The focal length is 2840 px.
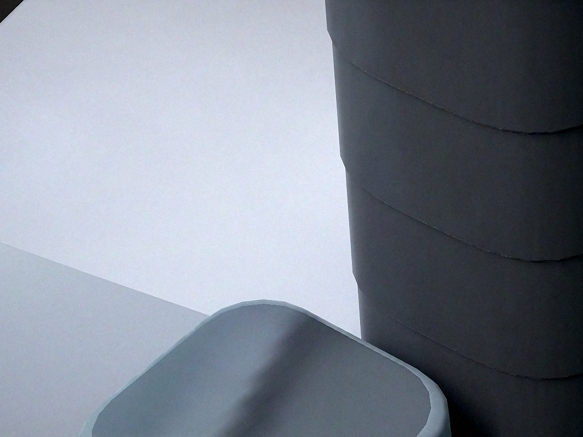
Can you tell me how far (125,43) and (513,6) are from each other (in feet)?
1.152

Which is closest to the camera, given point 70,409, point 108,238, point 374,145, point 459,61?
point 459,61

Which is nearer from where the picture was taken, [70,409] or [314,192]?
[70,409]

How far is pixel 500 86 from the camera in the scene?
25.15 inches

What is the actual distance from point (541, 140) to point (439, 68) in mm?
29

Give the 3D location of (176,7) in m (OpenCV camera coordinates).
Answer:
(-0.039, -0.072, 0.970)

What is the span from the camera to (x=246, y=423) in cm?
69.8

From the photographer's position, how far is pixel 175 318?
851mm

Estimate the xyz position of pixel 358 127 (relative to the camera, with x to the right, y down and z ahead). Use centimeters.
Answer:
(1.6, -2.2, 68.4)

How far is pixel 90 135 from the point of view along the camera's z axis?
922mm

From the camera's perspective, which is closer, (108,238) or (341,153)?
(341,153)

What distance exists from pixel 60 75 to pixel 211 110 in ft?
0.187

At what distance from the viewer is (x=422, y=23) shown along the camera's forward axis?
64.1cm

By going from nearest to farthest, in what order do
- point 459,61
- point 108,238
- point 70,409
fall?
point 459,61
point 70,409
point 108,238

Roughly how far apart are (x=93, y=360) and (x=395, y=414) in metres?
0.168

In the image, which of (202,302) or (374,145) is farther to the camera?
(202,302)

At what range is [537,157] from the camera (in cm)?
65.2

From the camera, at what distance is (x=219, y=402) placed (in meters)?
0.704

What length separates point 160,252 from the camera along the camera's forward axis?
874mm

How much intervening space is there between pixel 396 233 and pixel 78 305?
186 millimetres

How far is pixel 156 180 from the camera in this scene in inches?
35.46

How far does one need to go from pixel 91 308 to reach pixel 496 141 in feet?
0.775

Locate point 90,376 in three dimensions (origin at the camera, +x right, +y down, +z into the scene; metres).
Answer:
(-0.059, 0.046, 0.835)
